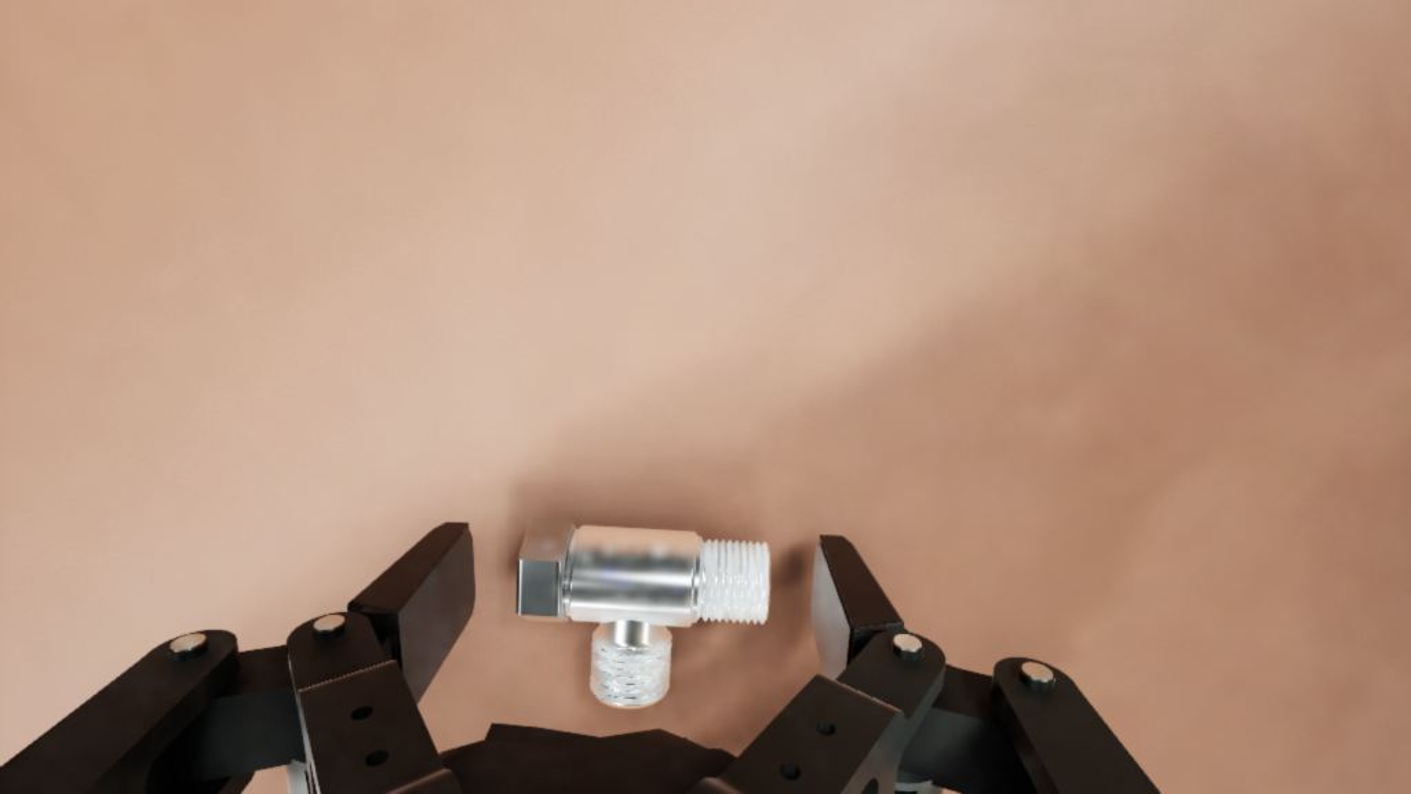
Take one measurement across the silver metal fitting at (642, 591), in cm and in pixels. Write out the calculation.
Real span ≈ 4.0 cm
Edge pixels: (631, 708), (648, 529)
Span in the image = √((648 − 631)² + (708 − 529)²) = 180 px
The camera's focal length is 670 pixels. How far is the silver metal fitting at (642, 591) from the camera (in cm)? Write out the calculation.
Depth = focal length × real span / span in the image = 670 × 4.0 / 180 = 14.9 cm
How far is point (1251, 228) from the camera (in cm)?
16.3
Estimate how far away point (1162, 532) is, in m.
0.170
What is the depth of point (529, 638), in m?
0.172
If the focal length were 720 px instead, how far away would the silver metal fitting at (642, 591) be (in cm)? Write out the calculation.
Depth = focal length × real span / span in the image = 720 × 4.0 / 180 = 16.0 cm
